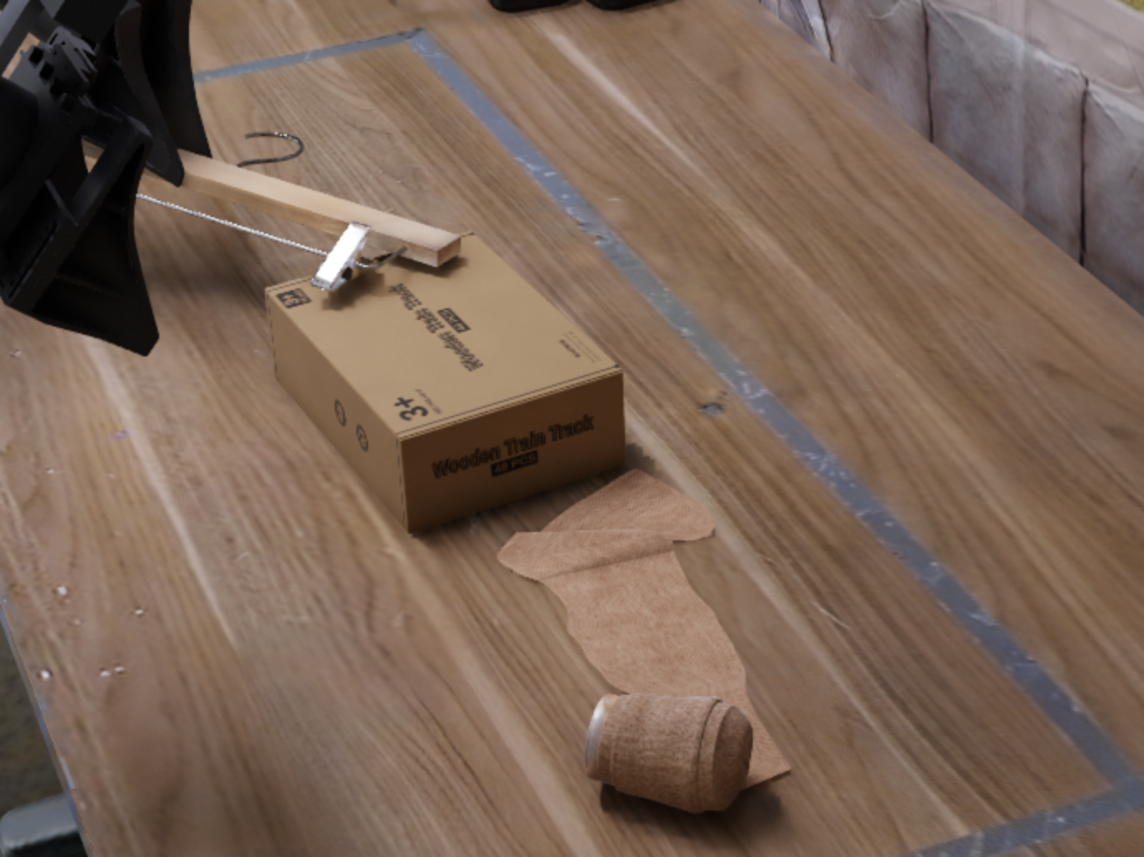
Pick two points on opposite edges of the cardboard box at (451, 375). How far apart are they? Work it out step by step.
Actual size ≈ 17.7 cm
Edge pixels: (310, 419), (585, 334)
Apparent size = √((585 − 310)² + (419 − 334)²) = 288 px
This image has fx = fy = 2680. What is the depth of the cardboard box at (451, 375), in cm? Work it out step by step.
Depth = focal length × actual size / apparent size = 2680 × 17.7 / 288 = 164.7 cm
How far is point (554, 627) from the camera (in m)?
1.442
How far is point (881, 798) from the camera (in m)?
1.308
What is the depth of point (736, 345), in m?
1.685
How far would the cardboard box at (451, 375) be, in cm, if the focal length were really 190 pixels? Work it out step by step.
Depth = focal length × actual size / apparent size = 190 × 17.7 / 288 = 11.7 cm
